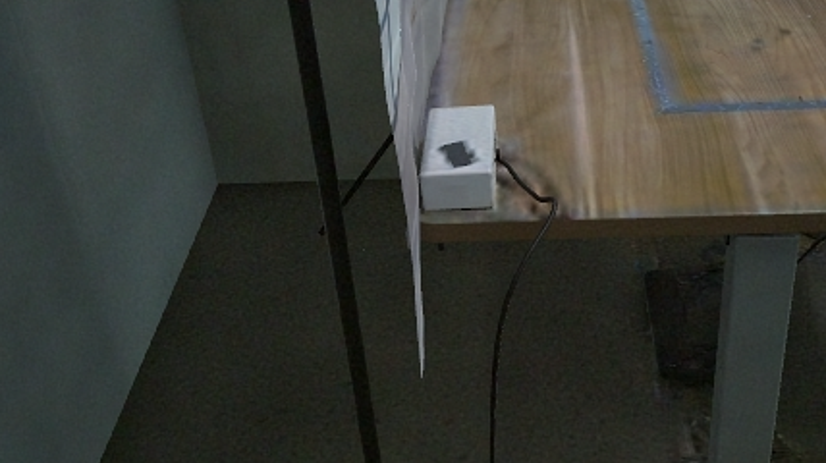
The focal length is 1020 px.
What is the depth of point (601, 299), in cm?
226.7
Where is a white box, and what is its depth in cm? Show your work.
Position in the image: (450, 172)
Opposite edges: (423, 157), (495, 157)
Apparent size = 495 - 423 = 72 px
Actual size ≈ 7.4 cm
Distance from the camera = focal length · actual size / apparent size = 1020 · 7.4 / 72 = 104.8 cm
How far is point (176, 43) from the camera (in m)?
2.468
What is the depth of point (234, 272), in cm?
241.7
